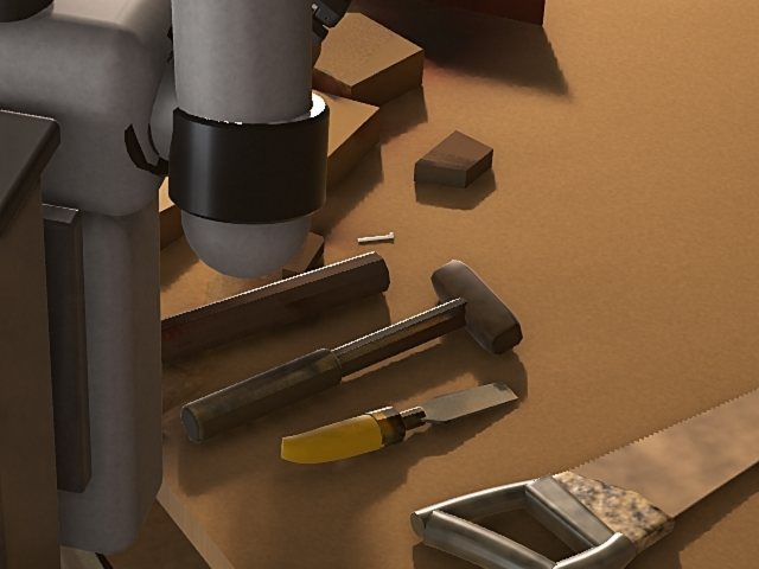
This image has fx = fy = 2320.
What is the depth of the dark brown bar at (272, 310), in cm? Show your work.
Physical size ≈ 3.6 cm
Edges: (264, 285), (278, 326)
Size in pixels = sqrt((278 - 264)^2 + (326 - 285)^2) = 43 px
Distance from the camera = focal length * physical size / size in pixels = 2320 * 3.6 / 43 = 194.2 cm
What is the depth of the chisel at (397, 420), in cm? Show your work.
Physical size ≈ 2.5 cm
Edges: (393, 407), (403, 439)
Size in pixels = sqrt((403 - 393)^2 + (439 - 407)^2) = 34 px
Distance from the camera = focal length * physical size / size in pixels = 2320 * 2.5 / 34 = 170.6 cm
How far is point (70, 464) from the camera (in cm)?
151.4
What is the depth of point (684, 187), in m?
2.109
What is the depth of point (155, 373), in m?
1.559
